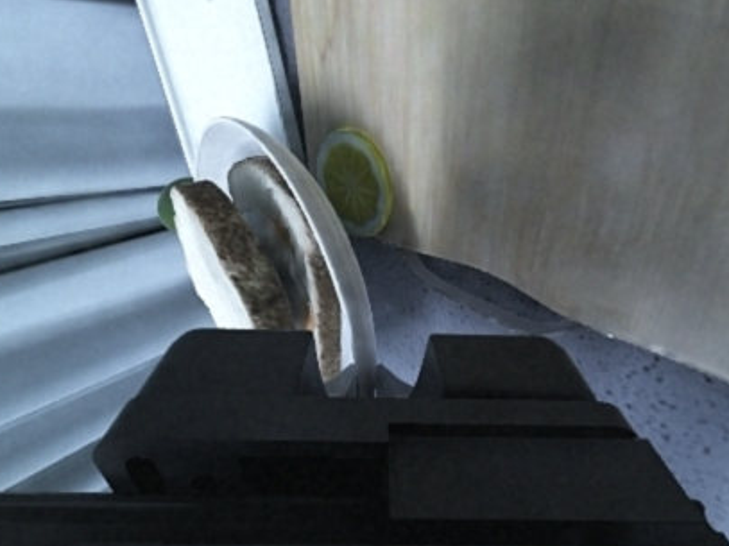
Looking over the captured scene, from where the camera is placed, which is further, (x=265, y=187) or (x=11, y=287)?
(x=11, y=287)

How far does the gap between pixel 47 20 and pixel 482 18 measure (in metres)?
0.527

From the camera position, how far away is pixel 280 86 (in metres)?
0.205

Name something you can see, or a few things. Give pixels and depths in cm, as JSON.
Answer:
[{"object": "bread slice", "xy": [219, 258], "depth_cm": 14.0}, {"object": "yellow lemon slice", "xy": [360, 169], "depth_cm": 16.1}, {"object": "white plate", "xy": [230, 144], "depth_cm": 19.1}]

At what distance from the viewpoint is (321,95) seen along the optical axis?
0.168 m

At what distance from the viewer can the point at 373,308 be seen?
0.245 m

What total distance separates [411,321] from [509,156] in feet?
0.427

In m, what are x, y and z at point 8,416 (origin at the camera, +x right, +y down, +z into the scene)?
(-0.427, 0.161, 0.445)

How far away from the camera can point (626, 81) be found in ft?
0.255

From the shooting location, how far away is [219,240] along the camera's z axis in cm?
14.2

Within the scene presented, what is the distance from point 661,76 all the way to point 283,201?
13.7 cm

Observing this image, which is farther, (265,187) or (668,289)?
(265,187)

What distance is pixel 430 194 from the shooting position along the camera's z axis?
0.461ft

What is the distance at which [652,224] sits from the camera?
0.088 metres

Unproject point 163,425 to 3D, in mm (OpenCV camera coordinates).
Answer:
(-21, 15, 39)

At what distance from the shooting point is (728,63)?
0.211 ft

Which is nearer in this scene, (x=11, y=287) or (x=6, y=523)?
(x=6, y=523)
